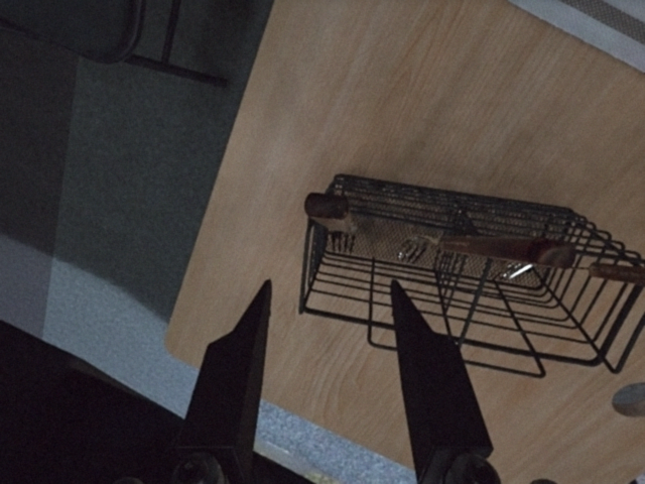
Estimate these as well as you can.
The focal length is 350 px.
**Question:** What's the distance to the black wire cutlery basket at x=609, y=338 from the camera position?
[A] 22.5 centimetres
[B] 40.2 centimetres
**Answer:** A

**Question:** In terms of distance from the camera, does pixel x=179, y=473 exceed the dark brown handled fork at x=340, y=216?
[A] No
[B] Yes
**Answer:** A

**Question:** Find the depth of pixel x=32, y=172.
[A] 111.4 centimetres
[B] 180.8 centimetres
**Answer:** A

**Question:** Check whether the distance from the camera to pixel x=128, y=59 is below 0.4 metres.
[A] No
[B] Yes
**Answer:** A

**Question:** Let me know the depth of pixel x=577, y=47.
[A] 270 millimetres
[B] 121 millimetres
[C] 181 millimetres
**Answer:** A

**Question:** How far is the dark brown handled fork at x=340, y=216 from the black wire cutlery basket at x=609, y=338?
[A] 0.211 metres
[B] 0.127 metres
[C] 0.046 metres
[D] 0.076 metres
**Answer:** A

